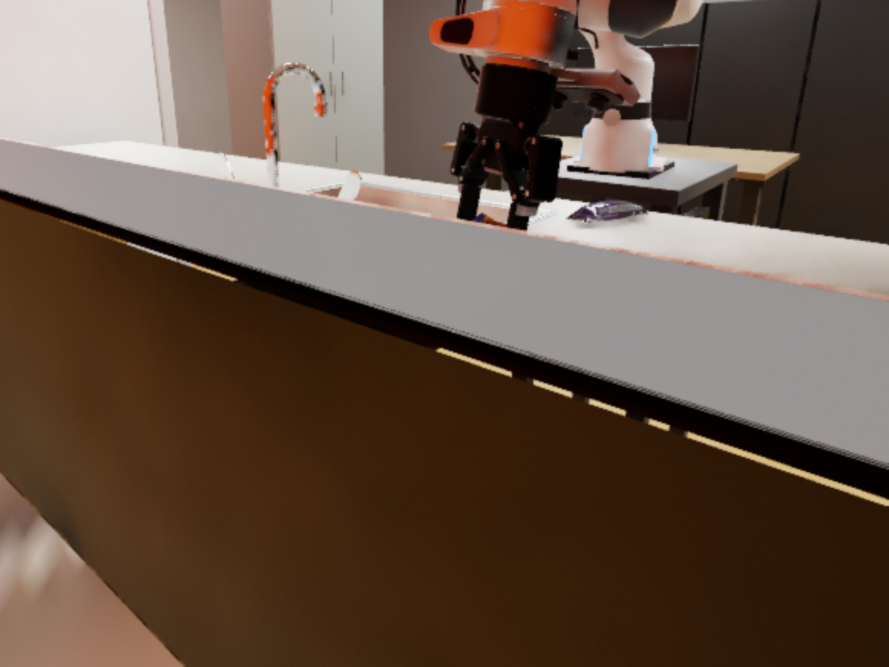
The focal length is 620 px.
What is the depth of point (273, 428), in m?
0.811
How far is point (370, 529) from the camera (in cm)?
72.8
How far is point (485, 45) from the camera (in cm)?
57.1
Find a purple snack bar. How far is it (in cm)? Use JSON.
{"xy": [592, 210], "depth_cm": 94.6}
